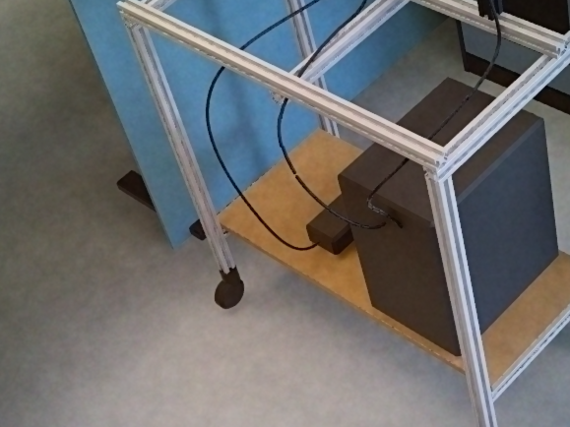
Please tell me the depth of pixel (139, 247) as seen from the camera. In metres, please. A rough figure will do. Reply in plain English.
Depth: 2.3 m.

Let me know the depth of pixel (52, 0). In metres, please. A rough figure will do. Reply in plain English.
Close to 2.8 m.

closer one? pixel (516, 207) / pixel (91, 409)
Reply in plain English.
Pixel (516, 207), I think.

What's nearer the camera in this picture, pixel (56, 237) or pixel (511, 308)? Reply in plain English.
Pretty sure it's pixel (511, 308).

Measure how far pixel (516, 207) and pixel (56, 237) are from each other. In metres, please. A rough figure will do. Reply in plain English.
Somewhere around 0.9 m.

